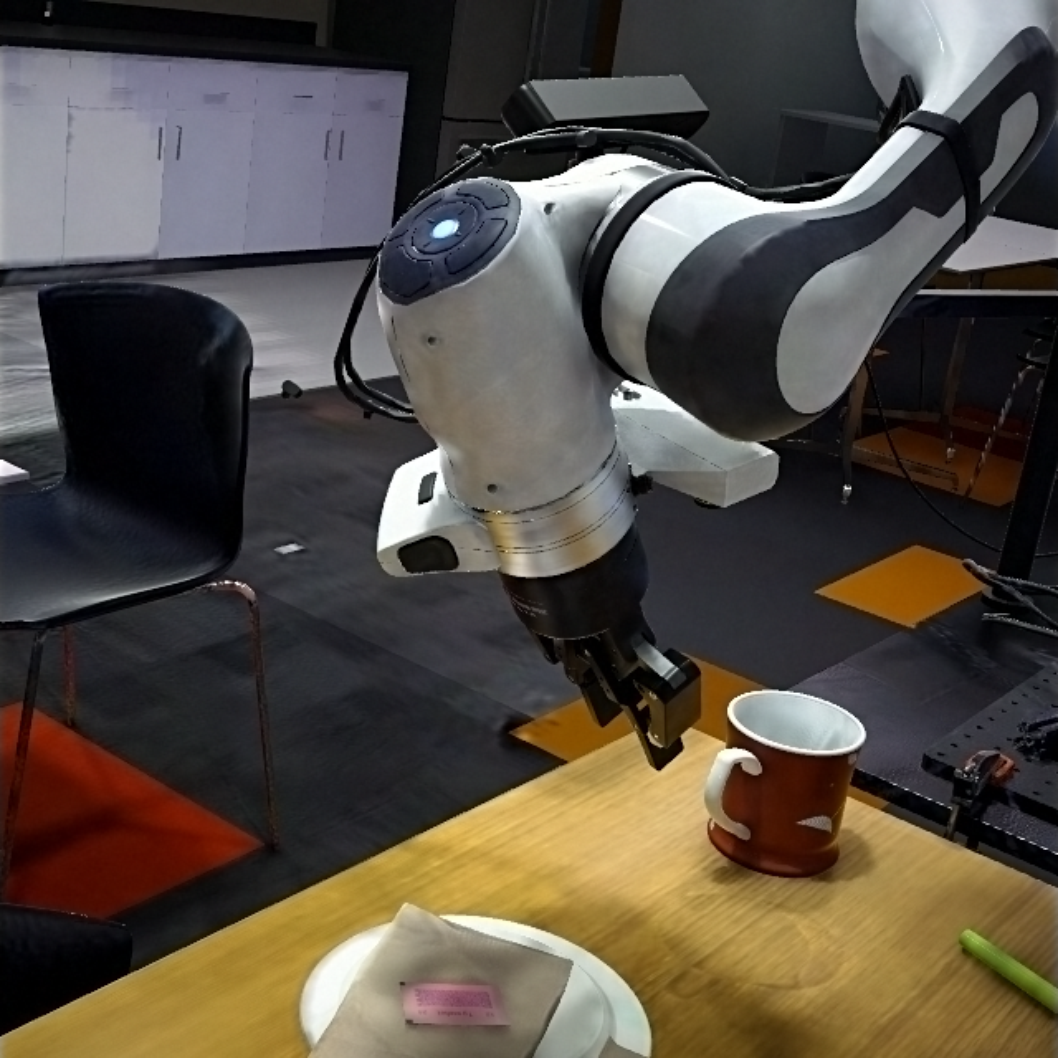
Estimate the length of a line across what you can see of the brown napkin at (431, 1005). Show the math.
Real size ≈ 10.5 cm
Edges: (353, 978), (538, 1043)
Apparent size = √((538 − 353)² + (1043 − 978)²) = 196 px
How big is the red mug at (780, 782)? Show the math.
Real size ≈ 12.8 cm
Edges: (760, 872), (800, 694)
Apparent size = √((800 − 760)² + (872 − 694)²) = 182 px
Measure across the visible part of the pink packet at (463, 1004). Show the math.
Real size ≈ 5.5 cm
Edges: (403, 1003), (505, 1005)
Apparent size = √((505 − 403)² + (1005 − 1003)²) = 102 px
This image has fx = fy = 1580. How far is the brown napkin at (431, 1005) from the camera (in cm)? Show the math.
Distance from the camera = focal length × real size / apparent size = 1580 × 10.5 / 196 = 84.6 cm
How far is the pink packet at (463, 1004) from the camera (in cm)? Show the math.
Distance from the camera = focal length × real size / apparent size = 1580 × 5.5 / 102 = 85.2 cm
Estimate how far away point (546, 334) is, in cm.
68.2
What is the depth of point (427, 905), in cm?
95.2
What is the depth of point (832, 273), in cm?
65.7
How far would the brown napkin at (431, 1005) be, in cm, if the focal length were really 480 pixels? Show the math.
Distance from the camera = focal length × real size / apparent size = 480 × 10.5 / 196 = 25.7 cm
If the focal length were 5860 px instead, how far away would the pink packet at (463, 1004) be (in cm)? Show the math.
Distance from the camera = focal length × real size / apparent size = 5860 × 5.5 / 102 = 316.0 cm
